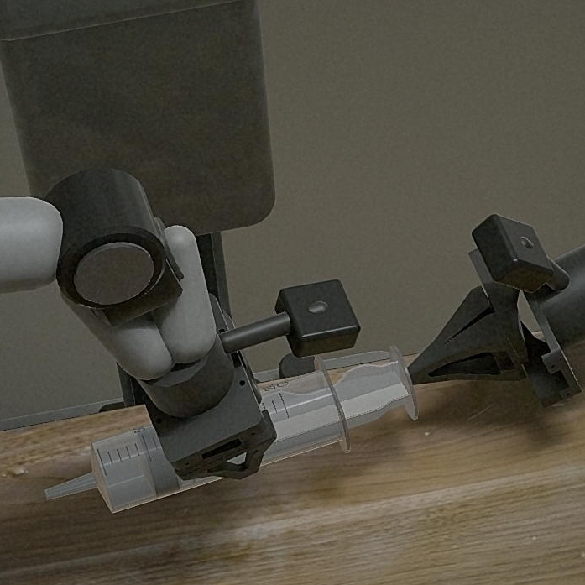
In this image, is the clear syringe at (368, 389) over 3 metres away from the camera? Reply YES or NO.

NO

The point at (461, 38) is less than 2 metres from camera, true? Reply YES or NO.

NO

From the camera's point of view, is the point at (477, 110) or the point at (22, 61) farther away?

The point at (477, 110).

For this image, determine the depth of the point at (310, 189). Answer in m.

About 2.95 metres.

